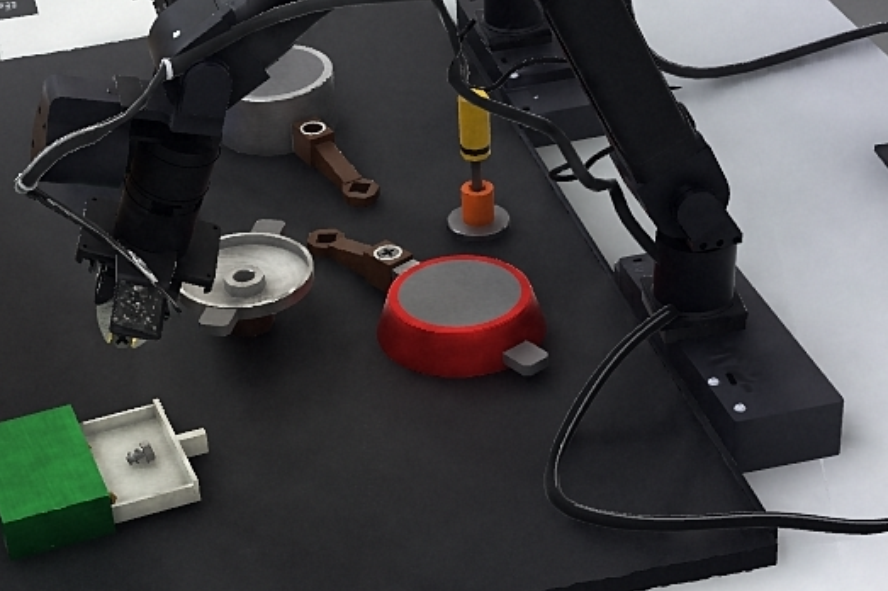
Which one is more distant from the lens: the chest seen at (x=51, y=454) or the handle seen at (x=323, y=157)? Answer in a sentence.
Of the pair the chest seen at (x=51, y=454) and the handle seen at (x=323, y=157), the one farther out is the handle.
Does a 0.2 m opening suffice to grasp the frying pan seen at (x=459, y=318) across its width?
Yes.
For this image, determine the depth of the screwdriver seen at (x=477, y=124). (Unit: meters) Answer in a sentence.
The image puts the screwdriver seen at (x=477, y=124) at a depth of 1.79 m.
